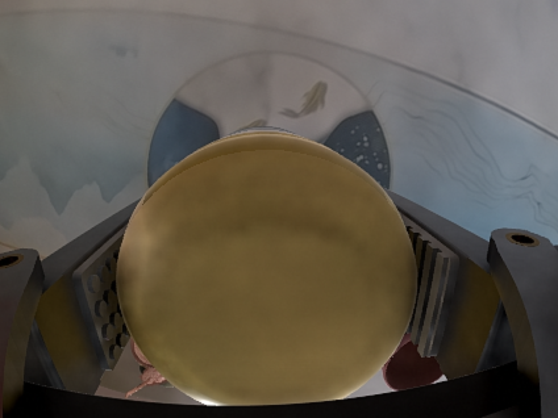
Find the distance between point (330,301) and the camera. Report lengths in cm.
About 5.2 centimetres from the camera.
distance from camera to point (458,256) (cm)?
That's 5.1 centimetres.
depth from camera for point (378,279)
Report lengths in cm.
Looks like 5.1 centimetres.
